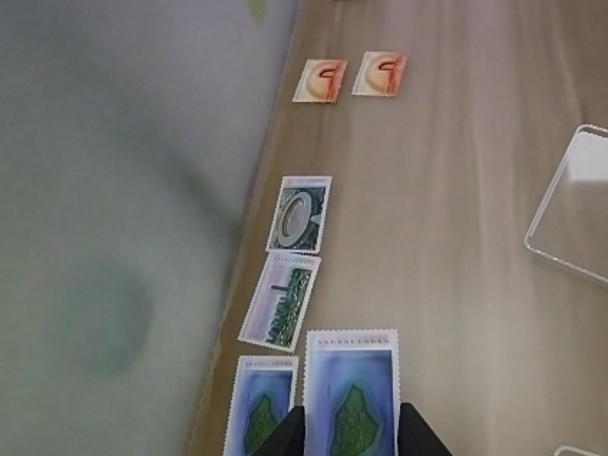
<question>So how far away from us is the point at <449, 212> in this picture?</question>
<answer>~18.6 cm</answer>
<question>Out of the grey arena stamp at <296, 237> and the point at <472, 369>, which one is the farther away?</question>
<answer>the grey arena stamp at <296, 237></answer>
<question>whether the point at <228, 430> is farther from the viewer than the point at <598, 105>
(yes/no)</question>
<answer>no</answer>
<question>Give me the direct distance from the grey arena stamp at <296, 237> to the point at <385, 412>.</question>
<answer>~11.5 cm</answer>
